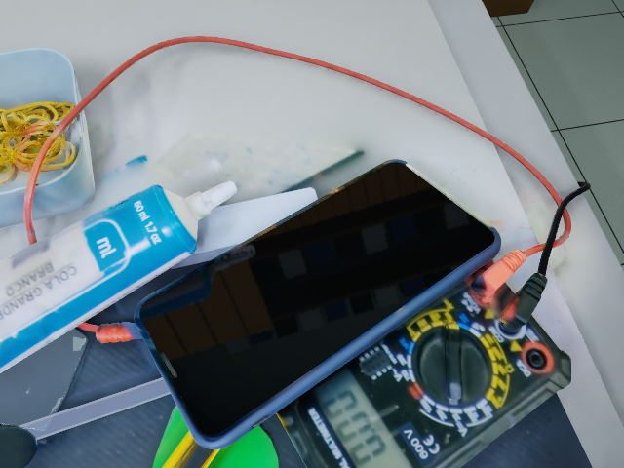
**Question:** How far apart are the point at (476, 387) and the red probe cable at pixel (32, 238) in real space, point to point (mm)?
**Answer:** 219 mm

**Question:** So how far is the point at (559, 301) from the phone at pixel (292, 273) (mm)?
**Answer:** 145 mm

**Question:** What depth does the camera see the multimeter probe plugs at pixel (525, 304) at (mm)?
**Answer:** 204 mm

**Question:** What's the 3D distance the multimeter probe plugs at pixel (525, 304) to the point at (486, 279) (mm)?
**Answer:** 19 mm

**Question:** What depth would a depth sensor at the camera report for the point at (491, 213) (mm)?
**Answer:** 277 mm

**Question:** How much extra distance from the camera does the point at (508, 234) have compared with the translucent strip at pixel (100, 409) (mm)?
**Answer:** 63 mm

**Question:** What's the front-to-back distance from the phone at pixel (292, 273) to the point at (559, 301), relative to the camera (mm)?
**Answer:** 34 mm

